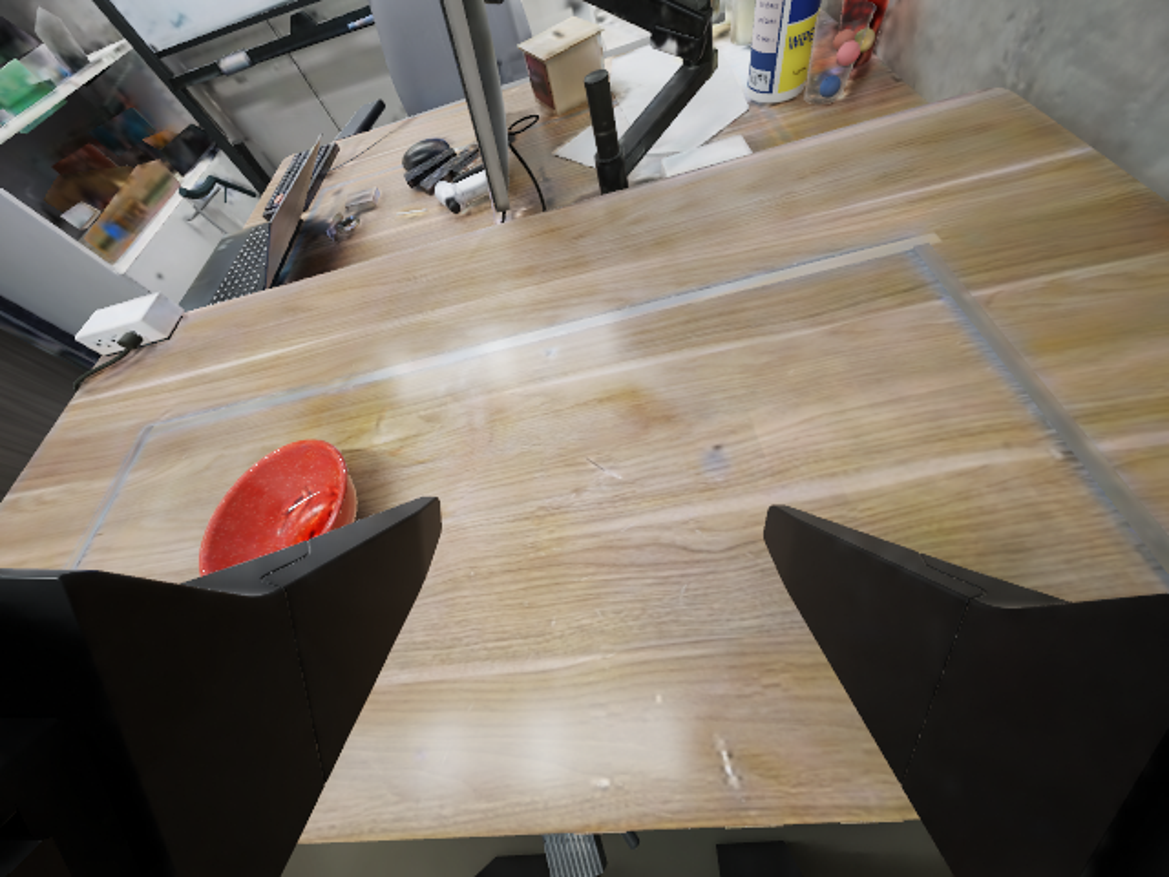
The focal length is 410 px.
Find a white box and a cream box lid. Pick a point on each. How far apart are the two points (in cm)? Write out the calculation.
White box: pixel (114, 322), depth ≈ 69.2 cm
Cream box lid: pixel (543, 46), depth ≈ 89.3 cm
Difference across the image ≈ 95.6 cm
Depth difference = 89.3 - 69.2 = 20.1 cm
Straight-line distance = sqrt(difference across the image^2 + depth difference^2) = sqrt(95.6^2 + 20.1^2) = 97.7 cm
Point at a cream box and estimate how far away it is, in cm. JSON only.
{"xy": [567, 70], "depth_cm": 89.5}
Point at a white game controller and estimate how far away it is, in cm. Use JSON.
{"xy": [457, 198], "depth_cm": 80.7}
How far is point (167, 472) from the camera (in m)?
0.55
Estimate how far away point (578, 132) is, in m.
0.90
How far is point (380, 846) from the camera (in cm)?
101.5
